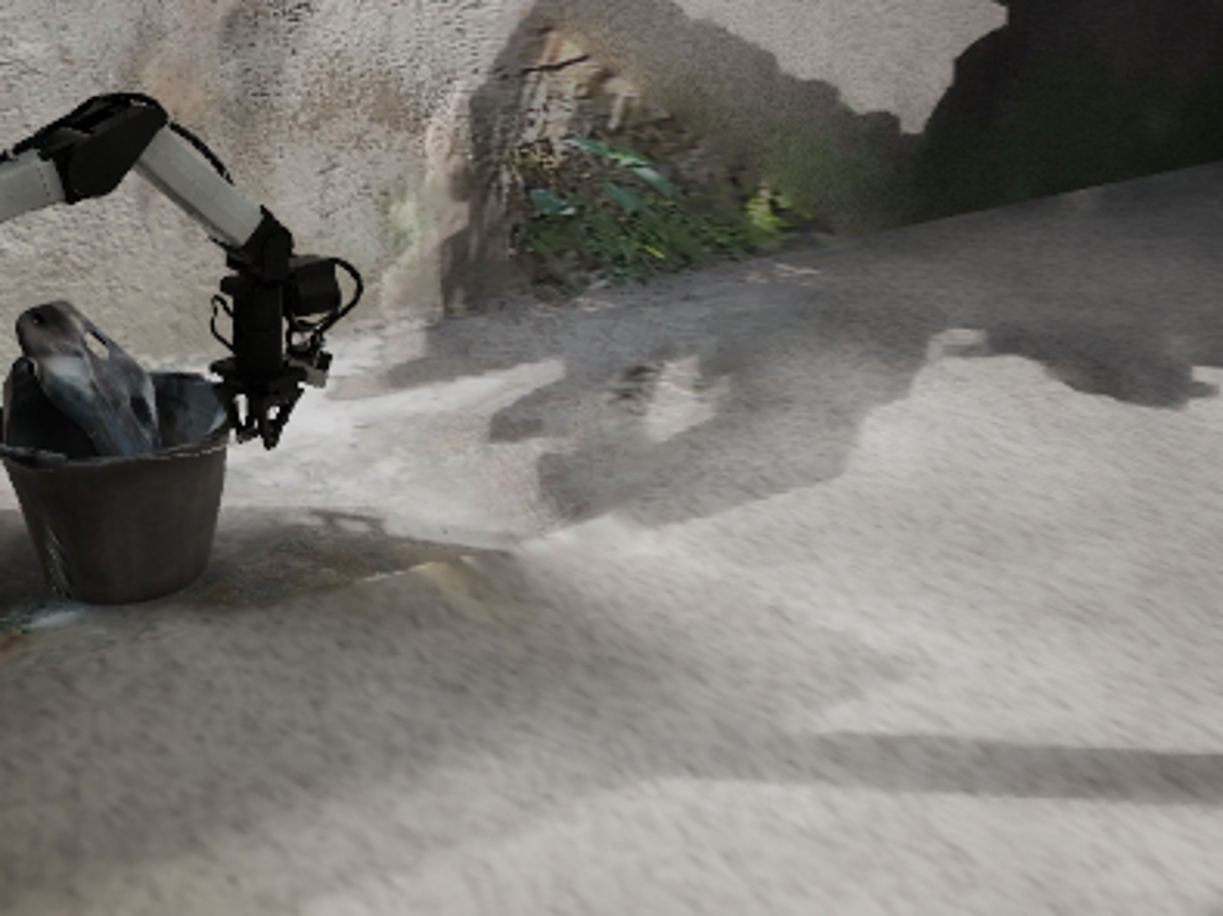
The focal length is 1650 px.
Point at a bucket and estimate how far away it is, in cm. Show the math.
Pixel: (82, 510)
Endpoints: (25, 517), (226, 466)
Span in pixels = sqrt((226 - 25)^2 + (517 - 466)^2) = 207 px
Physical span: about 23.6 cm
Depth = focal length * physical span / span in pixels = 1650 * 23.6 / 207 = 188.1 cm
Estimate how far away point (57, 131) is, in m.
1.74
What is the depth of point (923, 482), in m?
2.43
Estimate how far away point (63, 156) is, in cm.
169.9
